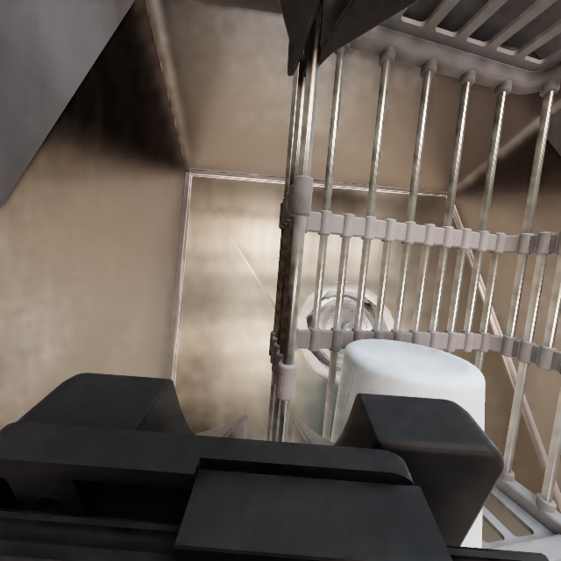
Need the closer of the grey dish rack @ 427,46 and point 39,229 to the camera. point 39,229
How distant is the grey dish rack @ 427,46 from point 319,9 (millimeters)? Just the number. 124
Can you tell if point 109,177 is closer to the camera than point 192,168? Yes.
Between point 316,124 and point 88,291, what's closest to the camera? point 88,291
